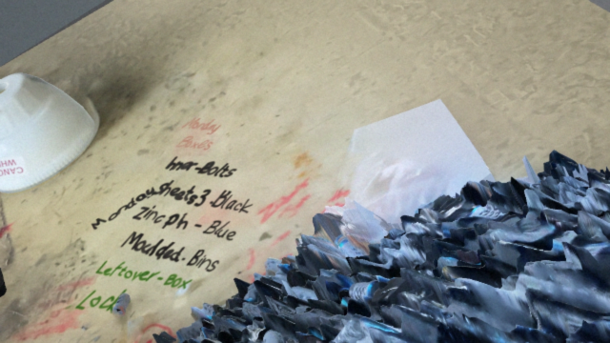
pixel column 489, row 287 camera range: 71.5 centimetres
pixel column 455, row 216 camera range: 83.8 centimetres
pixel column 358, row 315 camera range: 73.4 centimetres
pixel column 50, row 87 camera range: 132.3 centimetres
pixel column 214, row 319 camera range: 82.0 centimetres
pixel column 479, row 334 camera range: 69.4 centimetres
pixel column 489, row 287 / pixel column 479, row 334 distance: 3.5 centimetres
